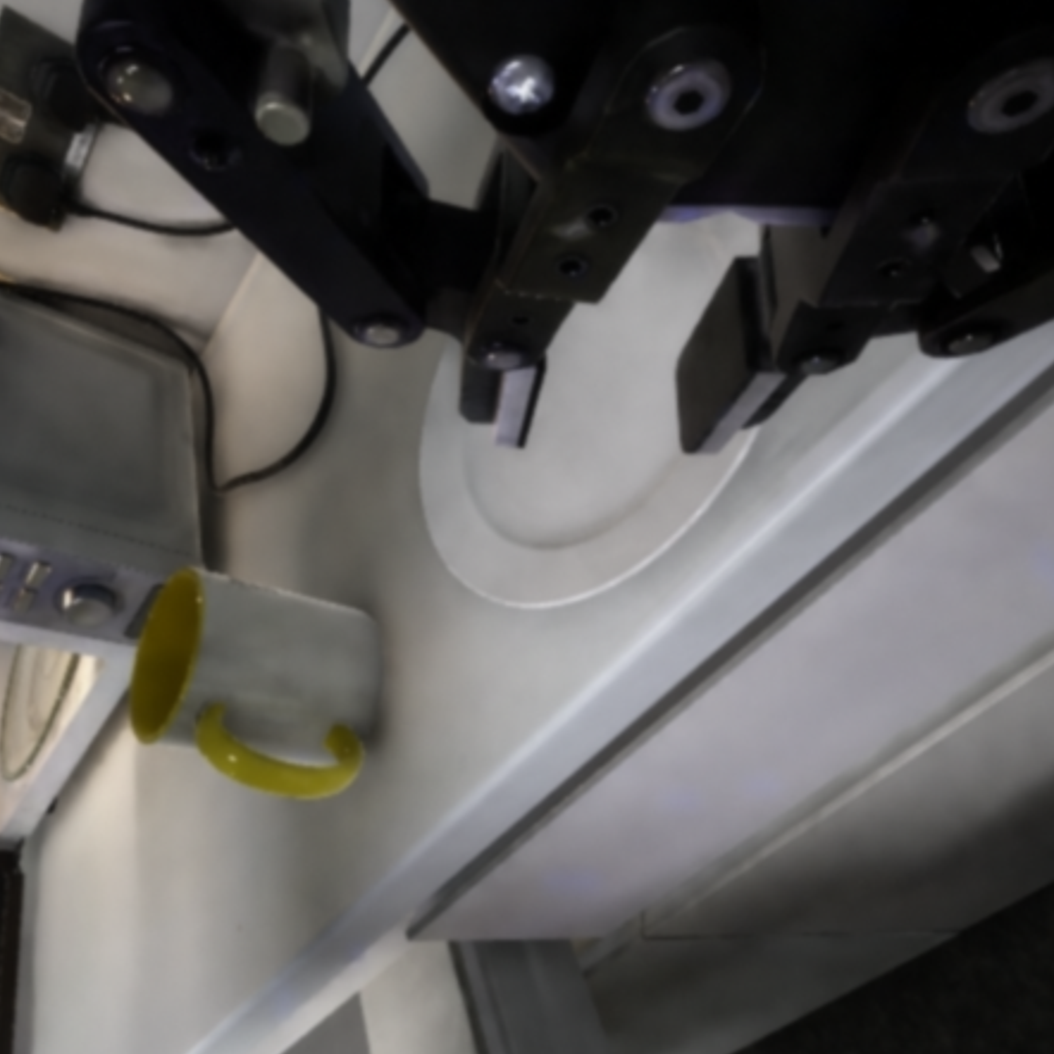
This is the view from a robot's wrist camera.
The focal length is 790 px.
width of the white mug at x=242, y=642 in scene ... 12.3 cm.
